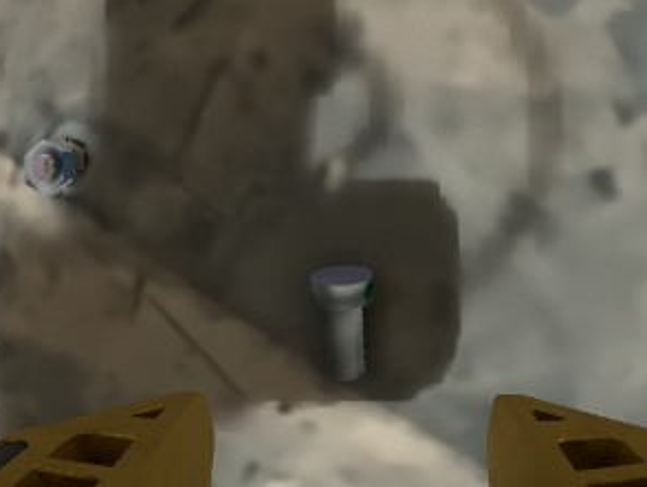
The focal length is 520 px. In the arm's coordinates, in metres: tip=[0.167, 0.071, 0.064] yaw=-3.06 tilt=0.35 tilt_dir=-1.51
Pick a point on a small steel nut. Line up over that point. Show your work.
Small steel nut: at (56, 153)
Spot straight below the gripper: (353, 327)
Offset right in the picture ~ -0.094 m
Offset up in the picture ~ 0.052 m
Picture right, in the arm's axes = (cos(yaw), sin(yaw)) = (cos(-3.06), sin(-3.06)) = (-0.997, -0.082)
Picture up, in the arm's axes = (-sin(yaw), cos(yaw)) = (0.082, -0.997)
Move = offset right * picture right + offset up * picture up = -0.094 * (-0.997, -0.082) + 0.052 * (0.082, -0.997) = (0.098, -0.044) m
Goal = tip + move = (0.167, 0.071) + (0.098, -0.044) = (0.265, 0.027) m
Length of the move = sqrt(0.098**2 + (-0.044)**2) = 0.107 m
Lined up to begin with (within 0.02 m)? 0.107 >= 0.02, so no
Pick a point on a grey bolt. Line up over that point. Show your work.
Grey bolt: at (348, 294)
Spot straight below the gripper: (353, 327)
Offset right in the picture ~ -0.001 m
Offset up in the picture ~ 0.011 m
Picture right, in the arm's axes = (cos(yaw), sin(yaw)) = (cos(-3.06), sin(-3.06)) = (-0.997, -0.082)
Picture up, in the arm's axes = (-sin(yaw), cos(yaw)) = (0.082, -0.997)
Move = offset right * picture right + offset up * picture up = -0.001 * (-0.997, -0.082) + 0.011 * (0.082, -0.997) = (0.002, -0.011) m
Goal = tip + move = (0.167, 0.071) + (0.002, -0.011) = (0.169, 0.060) m
Length of the move = sqrt(0.002**2 + (-0.011)**2) = 0.011 m
Lined up to begin with (within 0.02 m)? 0.011 < 0.02, so yes
